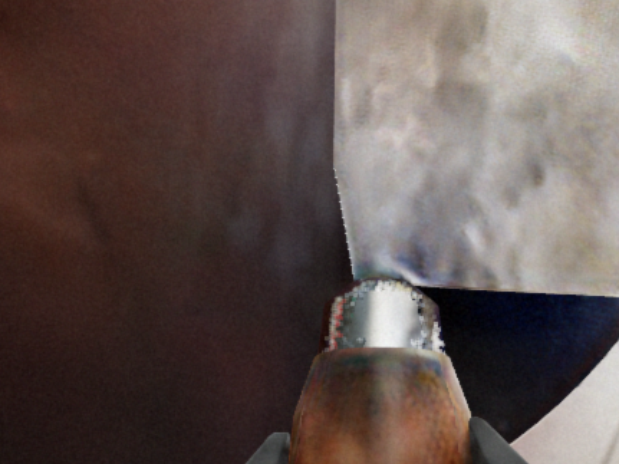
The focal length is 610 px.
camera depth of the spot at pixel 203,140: 21.4cm
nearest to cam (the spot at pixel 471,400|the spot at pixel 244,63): the spot at pixel 471,400
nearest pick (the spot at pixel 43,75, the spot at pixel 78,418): the spot at pixel 78,418
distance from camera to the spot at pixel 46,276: 20.7cm
